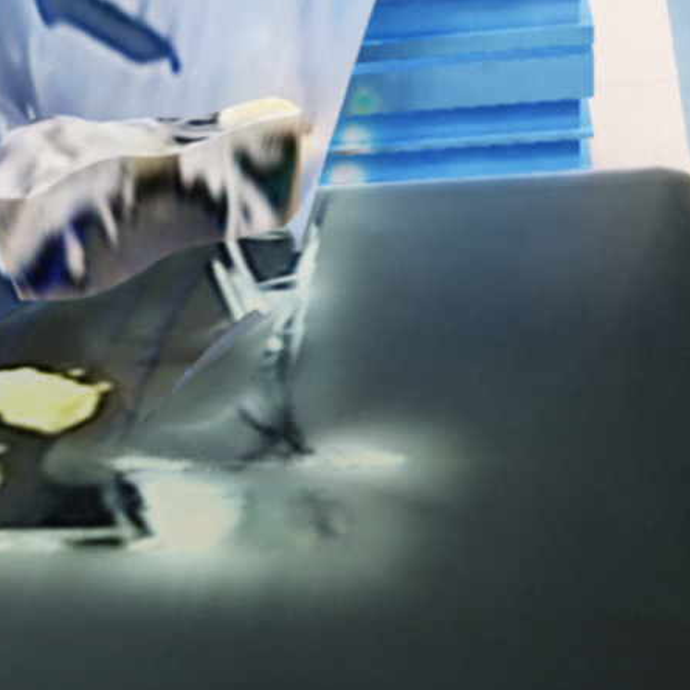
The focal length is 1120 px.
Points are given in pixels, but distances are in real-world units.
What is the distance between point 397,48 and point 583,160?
0.162m

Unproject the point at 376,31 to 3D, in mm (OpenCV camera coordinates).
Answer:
(21, -214, 757)

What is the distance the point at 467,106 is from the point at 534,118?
4.9cm

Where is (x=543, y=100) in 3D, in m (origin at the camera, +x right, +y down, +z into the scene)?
(0.136, -0.168, 0.762)

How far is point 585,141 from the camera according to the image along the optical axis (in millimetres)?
831

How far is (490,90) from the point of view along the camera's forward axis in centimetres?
76.3

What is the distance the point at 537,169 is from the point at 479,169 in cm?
4.1

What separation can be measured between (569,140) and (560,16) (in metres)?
0.090

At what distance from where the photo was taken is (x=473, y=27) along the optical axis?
2.452 feet

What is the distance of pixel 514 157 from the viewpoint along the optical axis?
2.622 ft

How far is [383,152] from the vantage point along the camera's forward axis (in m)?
0.808

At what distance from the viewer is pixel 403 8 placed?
745 mm

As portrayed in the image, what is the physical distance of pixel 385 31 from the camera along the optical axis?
756mm

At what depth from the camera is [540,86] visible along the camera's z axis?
0.757 metres

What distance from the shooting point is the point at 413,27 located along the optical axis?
2.467 feet

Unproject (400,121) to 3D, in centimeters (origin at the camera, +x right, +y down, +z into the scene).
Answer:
(4.0, -16.0, 79.3)
